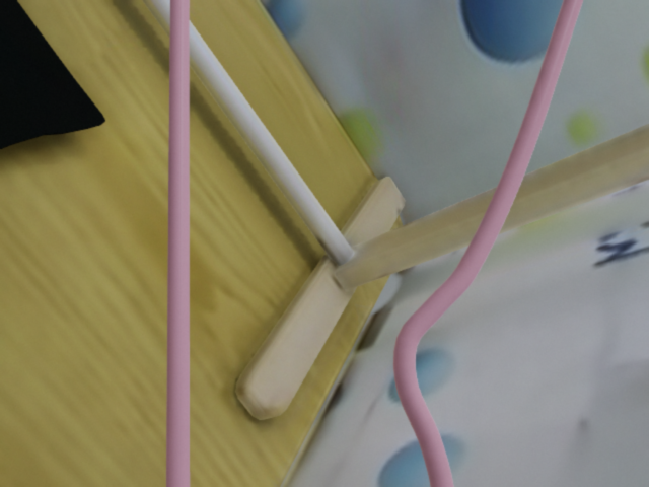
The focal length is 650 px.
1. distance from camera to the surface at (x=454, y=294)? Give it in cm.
11 centimetres
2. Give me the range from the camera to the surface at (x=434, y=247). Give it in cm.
32 centimetres
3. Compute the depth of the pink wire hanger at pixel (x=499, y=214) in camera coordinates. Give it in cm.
12 centimetres
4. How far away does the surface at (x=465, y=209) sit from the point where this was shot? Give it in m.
0.32 metres
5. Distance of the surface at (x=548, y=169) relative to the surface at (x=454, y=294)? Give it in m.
0.21 metres
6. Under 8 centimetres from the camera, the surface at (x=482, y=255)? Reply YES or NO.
NO
